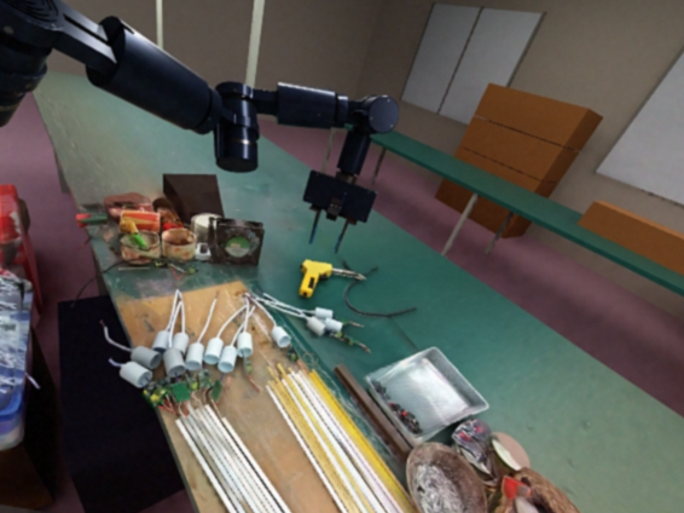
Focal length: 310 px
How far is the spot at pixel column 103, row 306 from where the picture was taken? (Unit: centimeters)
95.5 cm.

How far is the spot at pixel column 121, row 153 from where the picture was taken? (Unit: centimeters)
123.1 cm.

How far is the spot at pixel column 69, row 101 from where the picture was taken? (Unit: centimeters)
157.4 cm.

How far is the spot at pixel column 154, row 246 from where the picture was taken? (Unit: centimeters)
72.8 cm.

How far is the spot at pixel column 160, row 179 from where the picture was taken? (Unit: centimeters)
113.4 cm.

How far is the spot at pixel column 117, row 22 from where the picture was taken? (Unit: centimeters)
36.5 cm.

